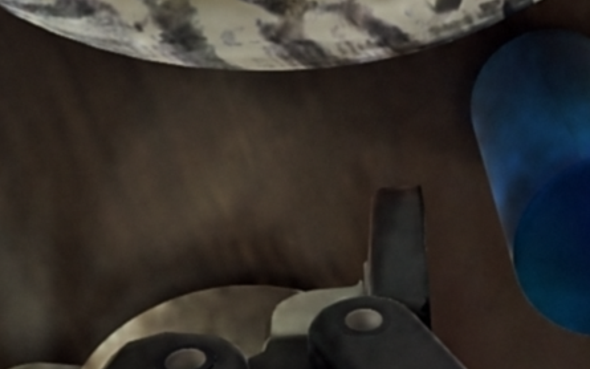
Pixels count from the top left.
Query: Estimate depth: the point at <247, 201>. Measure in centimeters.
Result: Roughly 22 centimetres
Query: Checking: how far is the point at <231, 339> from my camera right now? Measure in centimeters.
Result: Roughly 20 centimetres
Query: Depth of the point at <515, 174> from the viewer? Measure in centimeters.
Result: Roughly 17 centimetres
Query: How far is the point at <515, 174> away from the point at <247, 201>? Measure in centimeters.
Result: Roughly 7 centimetres
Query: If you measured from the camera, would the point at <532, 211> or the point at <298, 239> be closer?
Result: The point at <532, 211>
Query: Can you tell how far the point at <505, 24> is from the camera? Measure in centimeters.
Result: Roughly 21 centimetres
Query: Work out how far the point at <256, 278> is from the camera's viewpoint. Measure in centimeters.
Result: Roughly 23 centimetres
